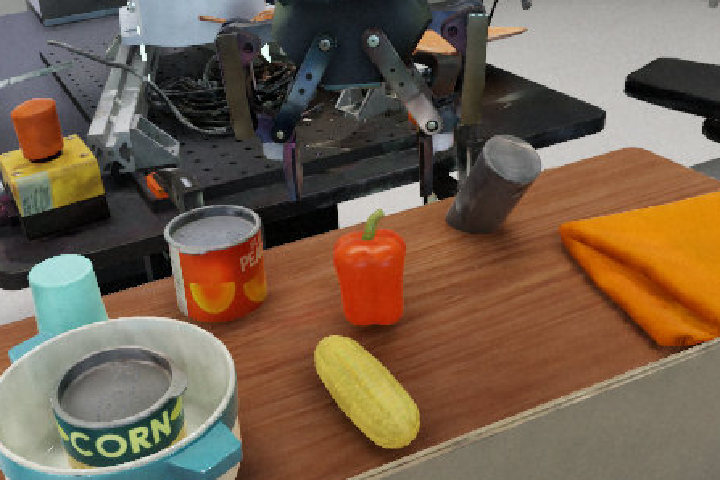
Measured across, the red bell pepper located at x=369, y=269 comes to 4.3 centimetres.
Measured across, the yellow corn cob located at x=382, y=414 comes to 3.3 centimetres.
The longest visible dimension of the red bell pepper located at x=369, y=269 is 7.0 centimetres.
